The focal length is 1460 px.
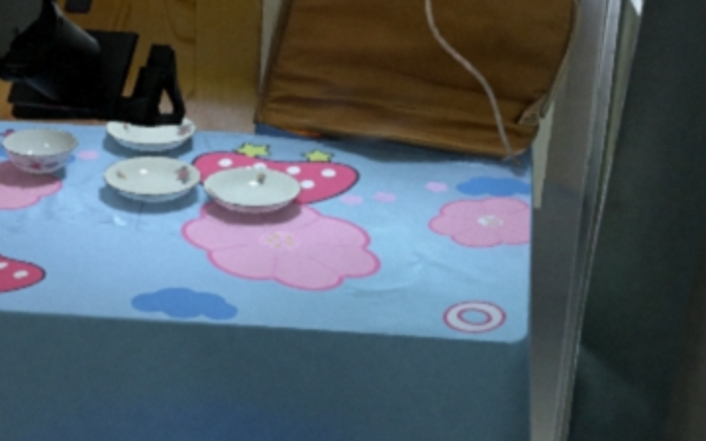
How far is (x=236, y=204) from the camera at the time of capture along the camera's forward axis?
1656mm

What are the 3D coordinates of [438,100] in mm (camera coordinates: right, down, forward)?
(113, -159, 1941)

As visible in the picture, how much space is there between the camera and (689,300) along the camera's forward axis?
4.981 ft

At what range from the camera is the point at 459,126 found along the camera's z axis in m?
1.917

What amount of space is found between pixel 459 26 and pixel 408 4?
0.240 feet

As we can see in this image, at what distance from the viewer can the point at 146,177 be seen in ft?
5.737

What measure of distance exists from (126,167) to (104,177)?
50 mm

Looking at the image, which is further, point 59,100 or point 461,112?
point 461,112

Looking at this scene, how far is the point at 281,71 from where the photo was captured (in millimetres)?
1954

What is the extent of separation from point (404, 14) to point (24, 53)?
93.0cm

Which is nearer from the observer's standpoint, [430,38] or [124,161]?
[124,161]

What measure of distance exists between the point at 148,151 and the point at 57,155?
5.84 inches

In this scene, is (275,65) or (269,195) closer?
(269,195)

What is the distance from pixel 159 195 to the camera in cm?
166.7

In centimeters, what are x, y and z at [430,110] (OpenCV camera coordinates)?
(10.2, -14.5, 192.9)

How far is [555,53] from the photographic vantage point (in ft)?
6.398

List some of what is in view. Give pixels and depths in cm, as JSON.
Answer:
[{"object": "white bowl", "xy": [30, 151], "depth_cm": 177.8}, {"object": "large white flowered plate", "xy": [261, 193], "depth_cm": 172.8}, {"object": "white flowered saucer dish", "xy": [175, 177], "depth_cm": 175.0}]

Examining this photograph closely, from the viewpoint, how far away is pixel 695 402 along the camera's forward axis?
1.565 metres
